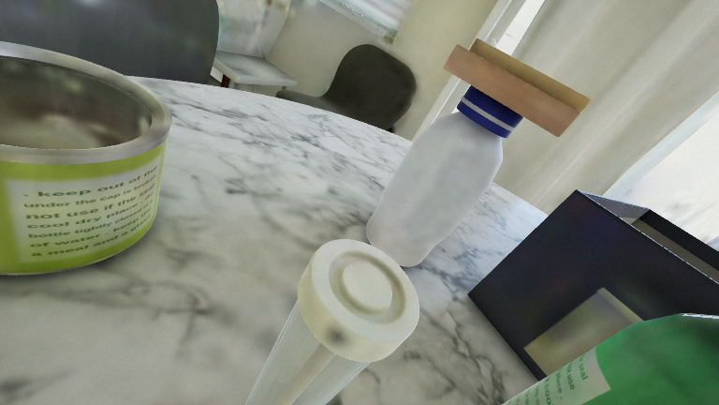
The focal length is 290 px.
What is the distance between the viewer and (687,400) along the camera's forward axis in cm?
8.5

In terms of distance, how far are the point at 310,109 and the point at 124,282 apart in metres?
0.343

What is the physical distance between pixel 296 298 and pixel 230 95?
0.890 feet

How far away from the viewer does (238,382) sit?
4.81 inches

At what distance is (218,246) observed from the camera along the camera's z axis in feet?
0.559

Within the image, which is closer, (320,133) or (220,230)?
(220,230)

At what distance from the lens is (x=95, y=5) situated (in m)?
0.637

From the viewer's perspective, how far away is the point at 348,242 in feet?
0.288

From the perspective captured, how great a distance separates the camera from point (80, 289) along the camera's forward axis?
0.401 ft

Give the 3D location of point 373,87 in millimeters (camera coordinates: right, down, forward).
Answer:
(69, -584, 1499)

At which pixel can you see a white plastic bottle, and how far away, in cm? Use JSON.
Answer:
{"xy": [418, 187], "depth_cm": 19.7}

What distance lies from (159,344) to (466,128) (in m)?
0.191

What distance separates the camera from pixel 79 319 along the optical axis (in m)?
0.114

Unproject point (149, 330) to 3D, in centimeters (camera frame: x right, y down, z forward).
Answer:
(-8.7, 5.3, 12.2)

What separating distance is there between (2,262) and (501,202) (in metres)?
0.545

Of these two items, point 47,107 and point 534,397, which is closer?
point 534,397

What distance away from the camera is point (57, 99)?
0.489ft

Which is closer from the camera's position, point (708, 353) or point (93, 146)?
point (708, 353)
